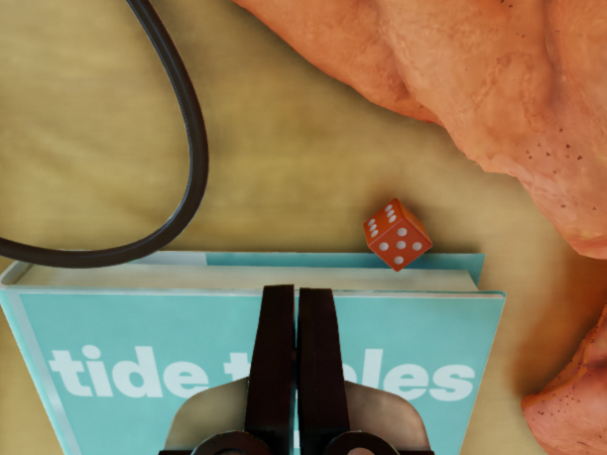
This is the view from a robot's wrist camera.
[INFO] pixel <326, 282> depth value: 5.8 inches
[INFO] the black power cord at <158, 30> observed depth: 4.1 inches
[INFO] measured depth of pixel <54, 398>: 6.2 inches
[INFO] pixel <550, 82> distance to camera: 3.5 inches
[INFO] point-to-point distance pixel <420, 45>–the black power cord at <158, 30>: 2.4 inches
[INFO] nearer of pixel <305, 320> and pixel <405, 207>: pixel <305, 320>
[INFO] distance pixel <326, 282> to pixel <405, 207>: 1.4 inches
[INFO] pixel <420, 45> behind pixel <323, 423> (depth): 1.1 inches
